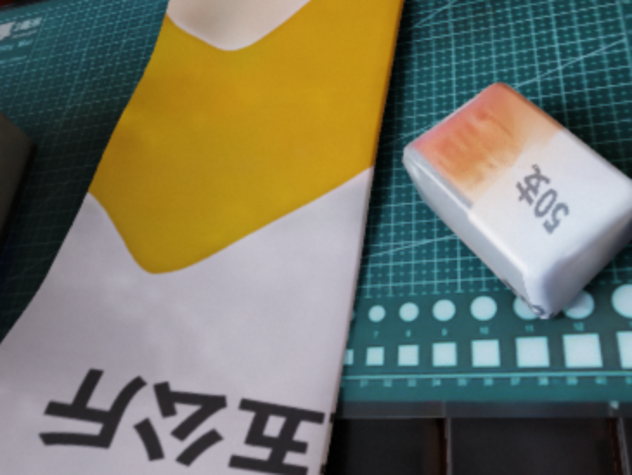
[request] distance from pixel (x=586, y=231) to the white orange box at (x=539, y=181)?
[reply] 2.5 cm.
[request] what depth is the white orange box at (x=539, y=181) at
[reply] 21.0 cm.
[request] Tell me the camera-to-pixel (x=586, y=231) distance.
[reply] 19.7 cm.
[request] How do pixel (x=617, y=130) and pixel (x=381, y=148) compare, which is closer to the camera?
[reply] Pixel (x=617, y=130).
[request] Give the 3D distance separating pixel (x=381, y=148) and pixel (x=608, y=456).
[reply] 16.0 cm.
